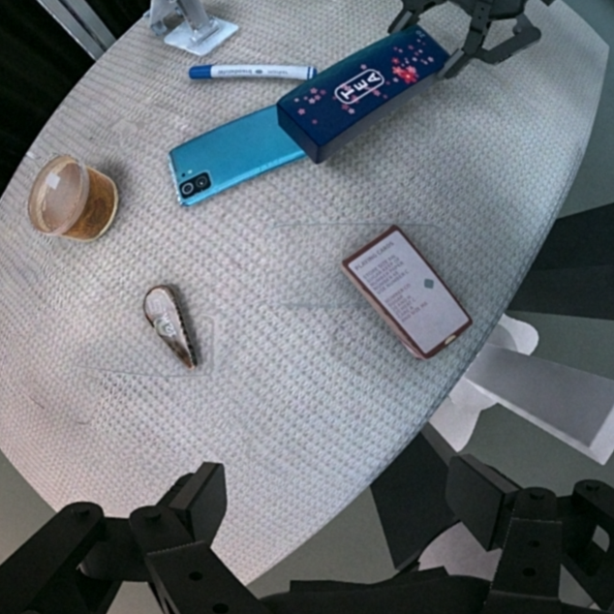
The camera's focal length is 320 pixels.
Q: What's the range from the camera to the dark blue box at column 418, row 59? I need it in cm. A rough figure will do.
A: It's 20cm away.
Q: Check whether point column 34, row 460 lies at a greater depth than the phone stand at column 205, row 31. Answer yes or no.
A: yes
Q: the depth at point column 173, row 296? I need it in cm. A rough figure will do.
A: Maybe 28cm.
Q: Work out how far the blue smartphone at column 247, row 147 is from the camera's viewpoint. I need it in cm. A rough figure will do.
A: Approximately 27cm.
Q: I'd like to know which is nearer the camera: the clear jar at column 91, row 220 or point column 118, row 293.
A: Should be the clear jar at column 91, row 220.
